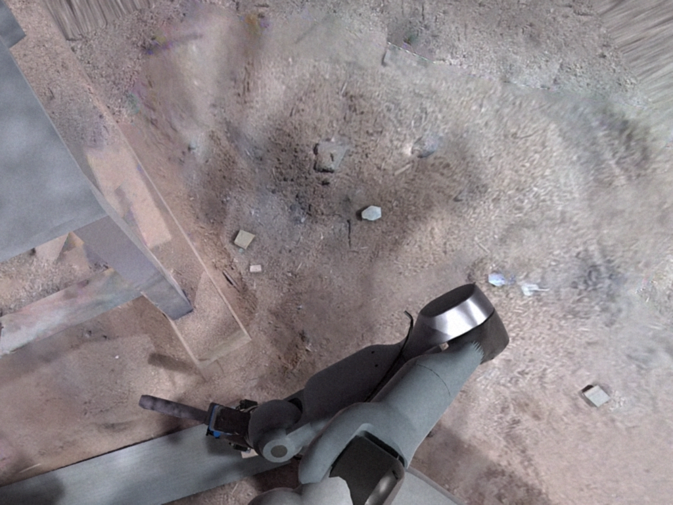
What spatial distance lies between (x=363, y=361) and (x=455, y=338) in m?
0.153

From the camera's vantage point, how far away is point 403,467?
1109 millimetres

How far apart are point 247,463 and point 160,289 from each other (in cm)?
48.0

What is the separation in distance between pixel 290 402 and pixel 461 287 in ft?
1.116

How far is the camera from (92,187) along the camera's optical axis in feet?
3.753

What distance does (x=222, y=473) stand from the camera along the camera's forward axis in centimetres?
179.2

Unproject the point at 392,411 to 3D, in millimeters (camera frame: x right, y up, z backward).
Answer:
(73, -210, -1118)

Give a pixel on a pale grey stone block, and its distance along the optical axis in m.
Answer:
(597, 401), 1.827 m

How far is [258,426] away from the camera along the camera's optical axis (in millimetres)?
1348

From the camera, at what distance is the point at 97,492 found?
1.784 metres

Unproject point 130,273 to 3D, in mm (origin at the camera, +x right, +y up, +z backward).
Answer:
(-334, -34, -1370)

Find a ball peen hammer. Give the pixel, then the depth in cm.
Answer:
(178, 411), 165.6 cm

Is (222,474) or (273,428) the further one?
(222,474)

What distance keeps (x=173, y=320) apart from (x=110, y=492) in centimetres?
38.6

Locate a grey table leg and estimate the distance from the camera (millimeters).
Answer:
[116, 248], 1242 millimeters

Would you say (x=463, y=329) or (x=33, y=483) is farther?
(x=33, y=483)

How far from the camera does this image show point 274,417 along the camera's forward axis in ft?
4.422

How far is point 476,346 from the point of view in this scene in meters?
1.252

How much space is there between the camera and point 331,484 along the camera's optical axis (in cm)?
103.9

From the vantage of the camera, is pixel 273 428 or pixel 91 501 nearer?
pixel 273 428
